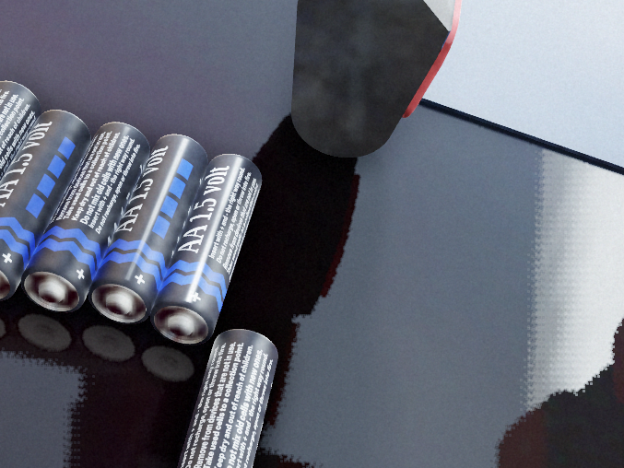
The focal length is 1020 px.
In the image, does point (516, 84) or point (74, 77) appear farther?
point (516, 84)

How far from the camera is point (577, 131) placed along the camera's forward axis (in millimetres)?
307

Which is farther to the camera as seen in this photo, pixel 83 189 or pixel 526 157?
pixel 526 157

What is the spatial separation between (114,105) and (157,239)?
2.30 inches

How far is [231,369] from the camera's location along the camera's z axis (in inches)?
7.78

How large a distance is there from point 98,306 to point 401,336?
0.07 m

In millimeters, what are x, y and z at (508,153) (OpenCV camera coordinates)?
(56, -23, 293)

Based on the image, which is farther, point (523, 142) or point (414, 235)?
point (523, 142)

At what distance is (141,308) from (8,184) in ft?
0.13

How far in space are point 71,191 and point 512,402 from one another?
109 millimetres

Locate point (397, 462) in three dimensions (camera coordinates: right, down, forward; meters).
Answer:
(0.018, 0.048, 0.212)

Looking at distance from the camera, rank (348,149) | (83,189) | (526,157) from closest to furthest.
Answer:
1. (83,189)
2. (348,149)
3. (526,157)

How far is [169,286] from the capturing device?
0.21 meters

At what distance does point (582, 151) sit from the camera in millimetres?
301

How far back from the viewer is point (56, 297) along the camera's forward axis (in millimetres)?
204

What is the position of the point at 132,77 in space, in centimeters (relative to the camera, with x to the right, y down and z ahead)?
(-4.8, -4.1, 26.7)

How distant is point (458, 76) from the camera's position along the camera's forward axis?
308 mm

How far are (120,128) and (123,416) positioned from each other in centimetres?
7.0

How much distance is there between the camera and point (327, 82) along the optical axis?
9.53 inches

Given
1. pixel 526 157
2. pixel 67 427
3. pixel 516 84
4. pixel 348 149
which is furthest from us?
pixel 516 84

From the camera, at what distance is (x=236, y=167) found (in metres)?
0.24

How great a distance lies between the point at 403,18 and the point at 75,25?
0.10m

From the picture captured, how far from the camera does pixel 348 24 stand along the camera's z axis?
23.0cm
